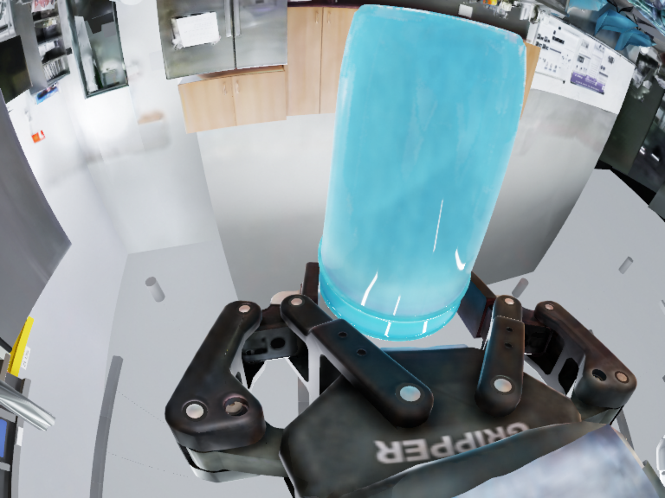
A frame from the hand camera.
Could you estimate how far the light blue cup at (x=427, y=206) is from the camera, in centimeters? 8.5
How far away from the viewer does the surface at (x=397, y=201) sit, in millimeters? 86
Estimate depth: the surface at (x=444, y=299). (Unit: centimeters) 11.6
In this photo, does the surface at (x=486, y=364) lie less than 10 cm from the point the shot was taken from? Yes.
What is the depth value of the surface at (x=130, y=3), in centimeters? 29.7
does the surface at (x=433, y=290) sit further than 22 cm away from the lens No.
